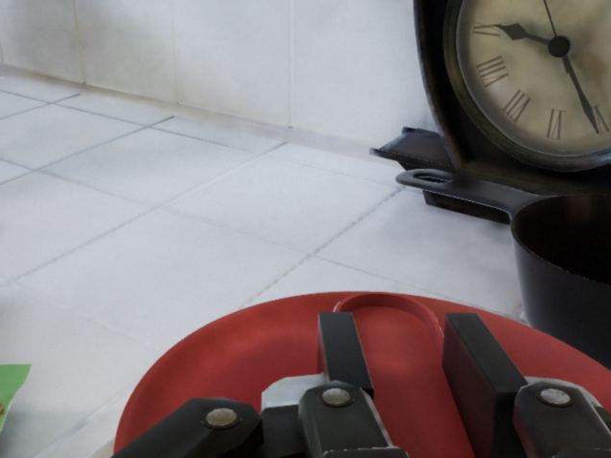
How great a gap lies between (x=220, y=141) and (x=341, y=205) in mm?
142

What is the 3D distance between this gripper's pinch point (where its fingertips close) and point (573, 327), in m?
0.175

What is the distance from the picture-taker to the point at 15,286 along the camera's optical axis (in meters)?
0.389

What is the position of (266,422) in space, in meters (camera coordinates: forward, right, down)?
(0.126, -0.006, 0.031)

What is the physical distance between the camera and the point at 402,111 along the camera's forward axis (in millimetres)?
529

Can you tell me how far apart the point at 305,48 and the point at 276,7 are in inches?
1.43

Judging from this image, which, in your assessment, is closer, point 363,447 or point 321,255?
point 363,447

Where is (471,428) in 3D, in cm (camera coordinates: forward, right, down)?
(14.8, 3.1, 3.8)

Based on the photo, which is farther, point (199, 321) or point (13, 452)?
point (199, 321)

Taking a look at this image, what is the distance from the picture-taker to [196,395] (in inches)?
6.97

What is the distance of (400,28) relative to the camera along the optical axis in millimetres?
507

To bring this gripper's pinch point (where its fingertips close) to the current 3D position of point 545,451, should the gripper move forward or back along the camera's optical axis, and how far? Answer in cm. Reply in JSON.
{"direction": "back", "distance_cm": 6.1}

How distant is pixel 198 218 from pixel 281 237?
5.5 cm

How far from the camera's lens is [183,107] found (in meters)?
0.639

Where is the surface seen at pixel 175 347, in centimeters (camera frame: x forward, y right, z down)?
(18.8, -3.2, 2.9)

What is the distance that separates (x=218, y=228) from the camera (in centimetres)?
45.0

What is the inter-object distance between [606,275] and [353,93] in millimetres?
229

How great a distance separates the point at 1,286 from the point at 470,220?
264mm

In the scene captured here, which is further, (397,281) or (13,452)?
(397,281)

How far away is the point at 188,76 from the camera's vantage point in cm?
62.3

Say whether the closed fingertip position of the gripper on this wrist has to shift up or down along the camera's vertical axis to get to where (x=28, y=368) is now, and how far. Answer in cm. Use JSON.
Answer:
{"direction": "down", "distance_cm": 2.5}

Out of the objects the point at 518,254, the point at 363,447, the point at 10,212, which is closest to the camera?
the point at 363,447

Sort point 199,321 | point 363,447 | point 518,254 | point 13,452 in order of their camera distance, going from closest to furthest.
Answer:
point 363,447 → point 13,452 → point 518,254 → point 199,321

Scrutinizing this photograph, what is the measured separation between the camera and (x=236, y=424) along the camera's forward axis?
11.4 centimetres

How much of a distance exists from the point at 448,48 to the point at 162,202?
19.5 centimetres

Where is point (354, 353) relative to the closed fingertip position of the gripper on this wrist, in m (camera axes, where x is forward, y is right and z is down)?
(-0.025, -0.011, -0.004)

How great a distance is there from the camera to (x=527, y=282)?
33.5 cm
